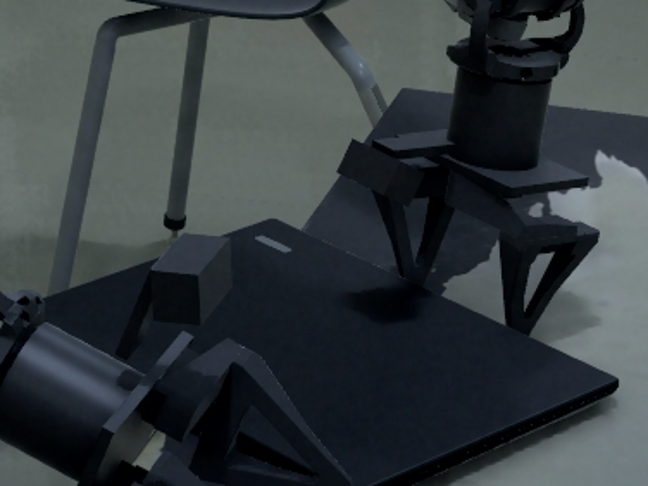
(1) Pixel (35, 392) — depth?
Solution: approximately 4.4 ft
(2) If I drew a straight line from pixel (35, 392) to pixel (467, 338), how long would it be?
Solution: approximately 1.6 ft
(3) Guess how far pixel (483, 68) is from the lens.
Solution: approximately 5.8 ft
